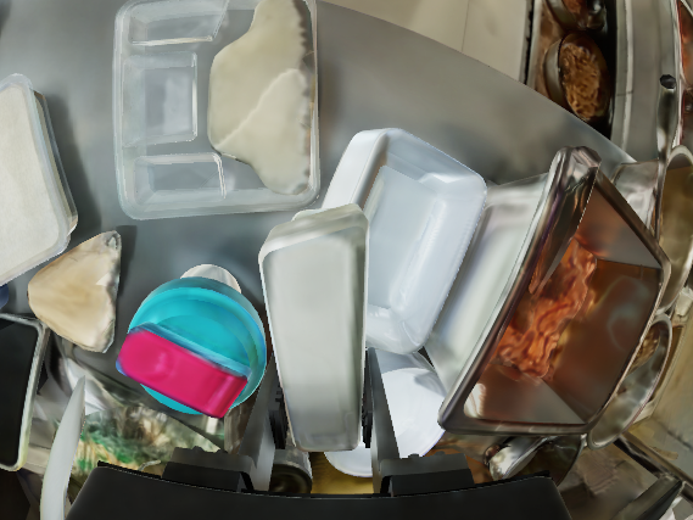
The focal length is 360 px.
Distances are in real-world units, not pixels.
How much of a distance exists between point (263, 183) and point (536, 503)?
0.972 feet

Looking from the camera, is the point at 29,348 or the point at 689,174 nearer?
the point at 29,348

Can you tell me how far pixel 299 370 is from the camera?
0.124 meters

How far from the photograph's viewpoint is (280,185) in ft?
0.993

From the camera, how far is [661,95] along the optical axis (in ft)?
0.668

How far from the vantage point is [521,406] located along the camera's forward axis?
0.352 metres

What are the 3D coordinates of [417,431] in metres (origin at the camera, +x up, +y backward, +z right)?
(-0.203, -0.385, 0.084)

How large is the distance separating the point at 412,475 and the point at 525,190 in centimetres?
28.5

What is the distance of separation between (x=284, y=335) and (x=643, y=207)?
517 mm

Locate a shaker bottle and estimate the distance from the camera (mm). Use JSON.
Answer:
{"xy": [197, 326], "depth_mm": 189}

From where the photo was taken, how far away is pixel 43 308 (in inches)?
10.28

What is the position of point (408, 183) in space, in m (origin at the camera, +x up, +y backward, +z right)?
(0.065, -0.297, 0.053)

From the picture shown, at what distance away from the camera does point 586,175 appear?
22.5cm

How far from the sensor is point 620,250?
372mm

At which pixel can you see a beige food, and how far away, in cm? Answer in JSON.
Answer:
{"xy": [261, 61], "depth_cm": 26.6}

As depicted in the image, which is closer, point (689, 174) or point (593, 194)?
point (593, 194)

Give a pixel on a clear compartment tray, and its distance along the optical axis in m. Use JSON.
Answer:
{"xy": [171, 55], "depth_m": 0.244}

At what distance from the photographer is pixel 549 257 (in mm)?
326

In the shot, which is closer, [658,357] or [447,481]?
[447,481]

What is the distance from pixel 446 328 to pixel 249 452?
0.923 ft
